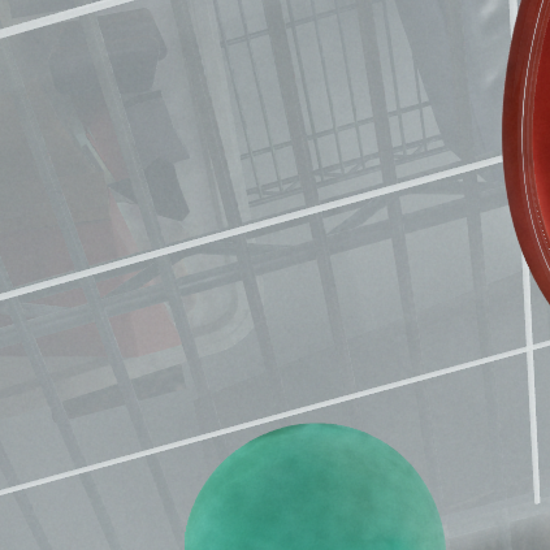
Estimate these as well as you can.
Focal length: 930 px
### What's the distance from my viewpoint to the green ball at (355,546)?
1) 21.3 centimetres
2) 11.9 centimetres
1

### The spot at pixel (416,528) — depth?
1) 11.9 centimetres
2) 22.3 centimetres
2

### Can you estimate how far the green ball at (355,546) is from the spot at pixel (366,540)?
0.3 centimetres.

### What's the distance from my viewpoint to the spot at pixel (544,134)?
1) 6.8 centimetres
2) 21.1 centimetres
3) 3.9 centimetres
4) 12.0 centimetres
2

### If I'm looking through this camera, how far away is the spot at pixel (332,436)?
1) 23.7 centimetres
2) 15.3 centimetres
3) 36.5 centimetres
1

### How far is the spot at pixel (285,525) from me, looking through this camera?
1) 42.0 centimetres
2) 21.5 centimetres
2

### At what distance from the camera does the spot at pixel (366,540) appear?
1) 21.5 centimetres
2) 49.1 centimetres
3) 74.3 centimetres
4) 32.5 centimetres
1

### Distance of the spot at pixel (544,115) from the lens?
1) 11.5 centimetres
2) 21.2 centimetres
2

